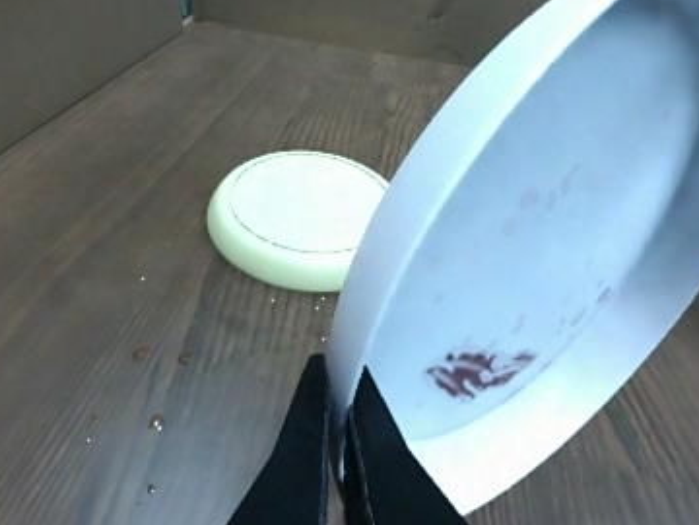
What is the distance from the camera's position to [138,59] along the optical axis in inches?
23.44

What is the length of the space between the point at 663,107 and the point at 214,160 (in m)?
0.395

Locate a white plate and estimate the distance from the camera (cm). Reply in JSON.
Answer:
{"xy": [597, 174], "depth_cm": 13.4}

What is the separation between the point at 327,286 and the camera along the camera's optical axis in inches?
13.41

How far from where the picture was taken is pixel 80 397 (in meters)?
0.257

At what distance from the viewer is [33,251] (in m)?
0.325

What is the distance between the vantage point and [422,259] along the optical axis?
0.108 metres

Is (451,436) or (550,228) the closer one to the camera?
(550,228)

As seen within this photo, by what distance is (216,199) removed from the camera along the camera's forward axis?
373 millimetres

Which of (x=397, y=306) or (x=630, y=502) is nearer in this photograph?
(x=397, y=306)

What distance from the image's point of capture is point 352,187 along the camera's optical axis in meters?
0.412

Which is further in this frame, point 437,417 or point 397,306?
point 437,417

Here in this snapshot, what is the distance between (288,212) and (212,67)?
0.380 meters

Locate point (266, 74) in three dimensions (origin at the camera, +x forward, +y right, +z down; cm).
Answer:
(62.5, -12.4, -27.9)

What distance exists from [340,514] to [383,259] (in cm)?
20.9

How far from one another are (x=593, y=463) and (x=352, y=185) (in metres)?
0.267

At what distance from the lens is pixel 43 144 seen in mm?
422

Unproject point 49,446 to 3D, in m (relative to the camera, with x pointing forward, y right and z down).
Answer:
(0.237, -0.160, 0.096)
